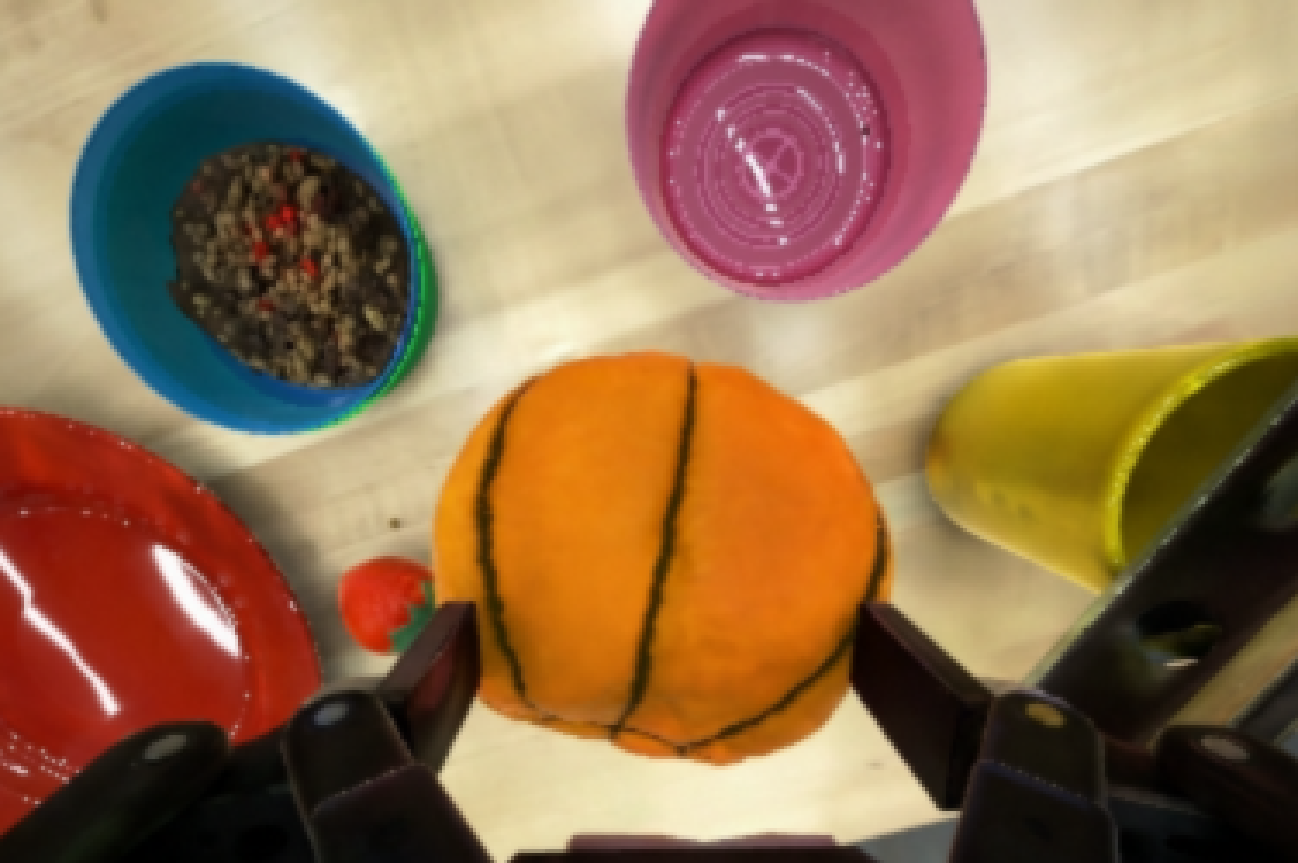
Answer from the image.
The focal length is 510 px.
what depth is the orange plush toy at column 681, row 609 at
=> ~10.6 centimeters
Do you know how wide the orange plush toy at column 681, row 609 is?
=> ~10.4 centimeters
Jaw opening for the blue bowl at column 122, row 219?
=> ~11.8 centimeters
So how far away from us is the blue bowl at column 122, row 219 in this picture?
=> ~18.7 centimeters
